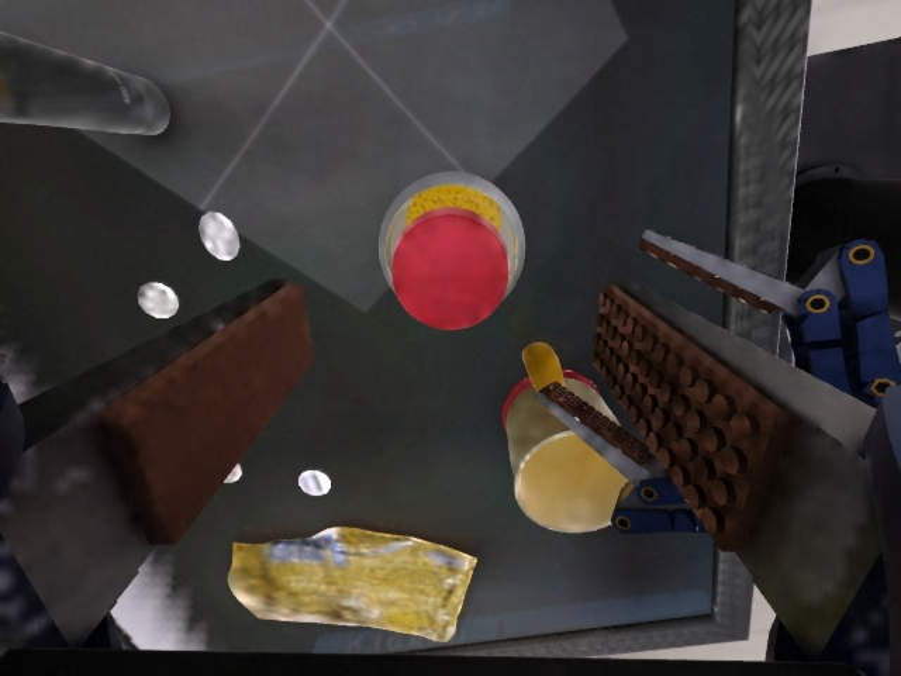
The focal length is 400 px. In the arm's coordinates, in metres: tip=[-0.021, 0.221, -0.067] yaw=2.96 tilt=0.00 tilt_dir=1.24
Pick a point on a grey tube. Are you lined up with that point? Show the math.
Grey tube: pixel (37, 68)
Going straight down, the gripper lands at: (451, 287)
Offset right in the image: about -0.193 m
Offset up in the image: about 0.076 m
Image right, in the arm's axes = (cos(yaw), sin(yaw)) = (cos(2.96), sin(2.96)) = (-0.984, 0.181)
Image up, in the arm's axes = (-sin(yaw), cos(yaw)) = (-0.181, -0.984)
Move = offset right * image right + offset up * image up = -0.193 * (-0.984, 0.181) + 0.076 * (-0.181, -0.984) = (0.176, -0.110) m
Goal = tip + move = (-0.021, 0.221) + (0.176, -0.110) = (0.155, 0.111) m
Distance to move = sqrt(0.176^2 + (-0.110)^2) = 0.208 m
Lined up (within 0.02 m)? 0.208 >= 0.02, so no
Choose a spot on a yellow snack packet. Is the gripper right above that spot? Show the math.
Yellow snack packet: pixel (355, 580)
Going straight down, the gripper lands at: (451, 287)
Offset right in the image: about -0.104 m
Offset up in the image: about -0.371 m
Image right, in the arm's axes = (cos(yaw), sin(yaw)) = (cos(2.96), sin(2.96)) = (-0.984, 0.181)
Image up, in the arm's axes = (-sin(yaw), cos(yaw)) = (-0.181, -0.984)
Move = offset right * image right + offset up * image up = -0.104 * (-0.984, 0.181) + (-0.371) * (-0.181, -0.984) = (0.169, 0.346) m
Goal = tip + move = (-0.021, 0.221) + (0.169, 0.346) = (0.148, 0.567) m
Distance to move = sqrt(0.169^2 + 0.346^2) = 0.385 m
Lined up (within 0.02 m)? 0.385 >= 0.02, so no
